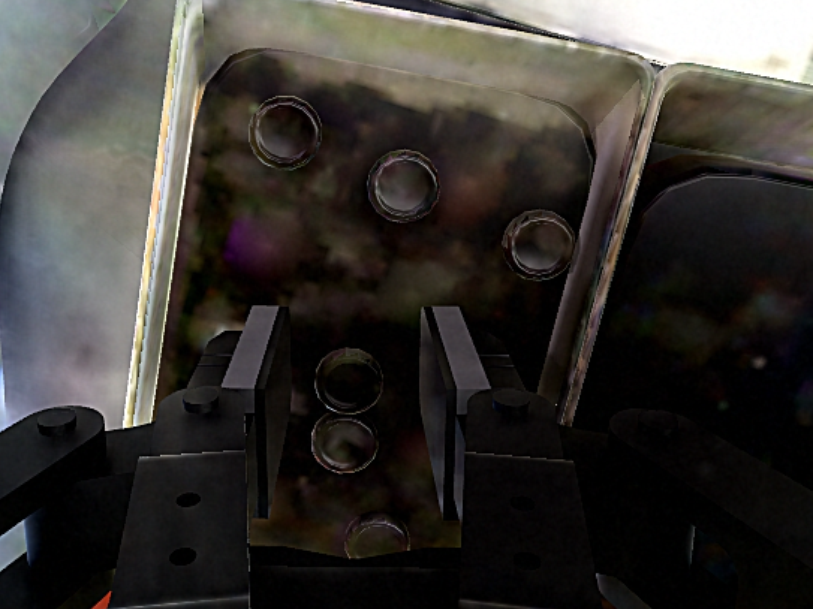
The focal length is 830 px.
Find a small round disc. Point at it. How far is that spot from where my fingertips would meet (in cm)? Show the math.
Where the fingertips would meet: pixel (355, 367), depth ≈ 15.4 cm
Small round disc: pixel (357, 383), depth ≈ 16.9 cm
Forward = object depth − fingertip depth = 16.9 − 15.4 = 1.5 cm
Right of the fingertips ≈ 0.1 cm
Down from the fingertips ≈ 0.6 cm
Straight-line distance = √(forward² + right² + down²) = √(1.5² + 0.1² + 0.6²) = 1.6 cm
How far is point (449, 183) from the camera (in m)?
0.161
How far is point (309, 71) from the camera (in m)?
0.156
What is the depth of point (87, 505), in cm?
10.8
